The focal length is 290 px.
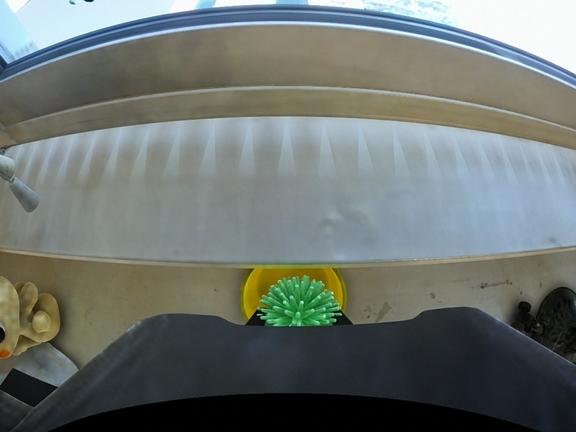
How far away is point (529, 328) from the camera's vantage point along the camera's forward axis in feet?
0.56

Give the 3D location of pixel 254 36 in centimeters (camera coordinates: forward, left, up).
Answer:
(10.9, 1.4, 7.7)

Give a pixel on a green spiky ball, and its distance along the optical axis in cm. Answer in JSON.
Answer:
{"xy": [312, 307], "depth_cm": 12.3}

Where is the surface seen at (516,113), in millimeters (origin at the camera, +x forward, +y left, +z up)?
(140, -146, 65)

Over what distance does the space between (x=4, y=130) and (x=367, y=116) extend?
0.26 m

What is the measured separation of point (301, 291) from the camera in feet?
0.40

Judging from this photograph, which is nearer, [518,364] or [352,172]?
[518,364]

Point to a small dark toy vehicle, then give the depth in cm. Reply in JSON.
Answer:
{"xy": [523, 323], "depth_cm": 17.4}

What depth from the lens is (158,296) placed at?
193mm

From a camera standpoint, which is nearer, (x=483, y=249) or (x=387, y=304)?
(x=483, y=249)

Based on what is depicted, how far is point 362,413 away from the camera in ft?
0.05

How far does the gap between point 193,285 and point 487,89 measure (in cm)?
22.7

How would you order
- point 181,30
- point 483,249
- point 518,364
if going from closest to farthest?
point 518,364
point 181,30
point 483,249

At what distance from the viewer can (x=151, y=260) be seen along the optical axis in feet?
0.43

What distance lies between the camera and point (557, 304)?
17.8 cm

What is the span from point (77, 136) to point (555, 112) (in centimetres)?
32.1

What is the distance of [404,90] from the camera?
0.14m

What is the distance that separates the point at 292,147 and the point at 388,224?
0.06 m

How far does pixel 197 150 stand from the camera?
0.15 metres
